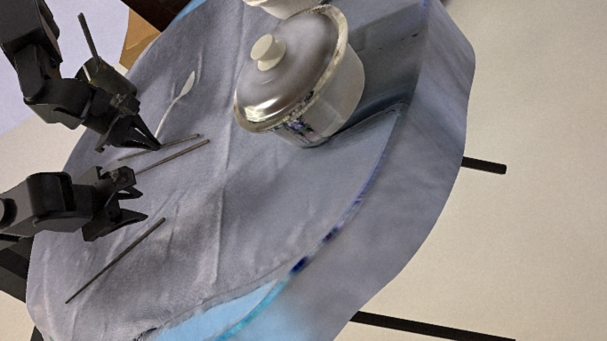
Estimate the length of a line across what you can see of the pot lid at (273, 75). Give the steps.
True size ≈ 19.5 cm
Opposite edges: (240, 114), (327, 16)
Apparent size = sqrt((327 - 240)^2 + (114 - 16)^2) = 131 px
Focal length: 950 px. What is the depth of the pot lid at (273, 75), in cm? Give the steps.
Distance = focal length * true size / apparent size = 950 * 19.5 / 131 = 141.4 cm
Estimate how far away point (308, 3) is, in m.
1.65
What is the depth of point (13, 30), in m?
1.79
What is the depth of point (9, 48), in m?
1.78
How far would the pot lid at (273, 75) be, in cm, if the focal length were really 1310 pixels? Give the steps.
Distance = focal length * true size / apparent size = 1310 * 19.5 / 131 = 195.0 cm
